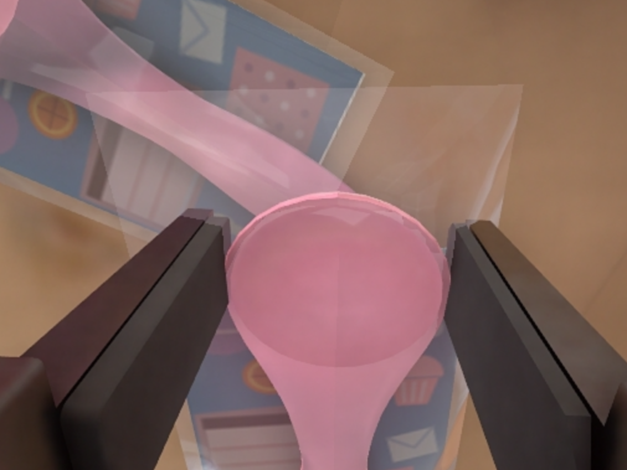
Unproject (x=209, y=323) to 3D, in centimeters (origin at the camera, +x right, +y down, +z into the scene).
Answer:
(-1.5, 1.3, 6.4)

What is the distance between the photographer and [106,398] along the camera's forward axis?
0.037 metres

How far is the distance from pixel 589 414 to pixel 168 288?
0.043 m

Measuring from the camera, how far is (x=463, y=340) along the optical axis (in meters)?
0.061

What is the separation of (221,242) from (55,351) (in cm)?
3.1

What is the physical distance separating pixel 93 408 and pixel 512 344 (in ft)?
0.125

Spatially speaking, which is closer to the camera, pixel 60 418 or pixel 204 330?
pixel 60 418

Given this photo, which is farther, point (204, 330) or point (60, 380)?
point (204, 330)

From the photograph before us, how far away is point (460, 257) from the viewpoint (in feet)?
0.213

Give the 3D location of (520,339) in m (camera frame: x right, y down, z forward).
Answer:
(0.020, 0.010, 0.042)

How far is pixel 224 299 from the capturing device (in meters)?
0.072

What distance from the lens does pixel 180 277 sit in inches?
2.15

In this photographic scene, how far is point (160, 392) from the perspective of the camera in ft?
0.156

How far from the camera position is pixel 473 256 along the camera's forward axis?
0.059 meters

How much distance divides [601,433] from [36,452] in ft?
0.137

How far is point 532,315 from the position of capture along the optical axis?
0.047m

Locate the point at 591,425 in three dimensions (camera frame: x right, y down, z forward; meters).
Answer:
(0.022, 0.015, 0.034)

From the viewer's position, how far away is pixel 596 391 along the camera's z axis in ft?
0.119

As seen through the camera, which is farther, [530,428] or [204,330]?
[204,330]
